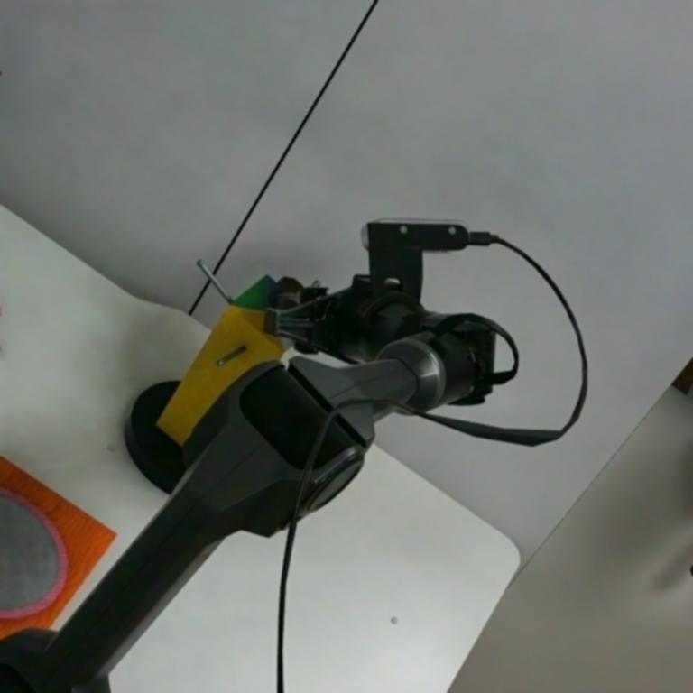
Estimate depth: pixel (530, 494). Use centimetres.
241
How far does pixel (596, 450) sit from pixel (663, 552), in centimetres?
12
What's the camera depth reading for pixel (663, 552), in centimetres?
238
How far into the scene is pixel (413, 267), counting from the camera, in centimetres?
206
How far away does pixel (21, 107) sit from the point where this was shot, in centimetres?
240
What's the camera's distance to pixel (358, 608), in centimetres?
230
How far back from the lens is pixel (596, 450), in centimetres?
235
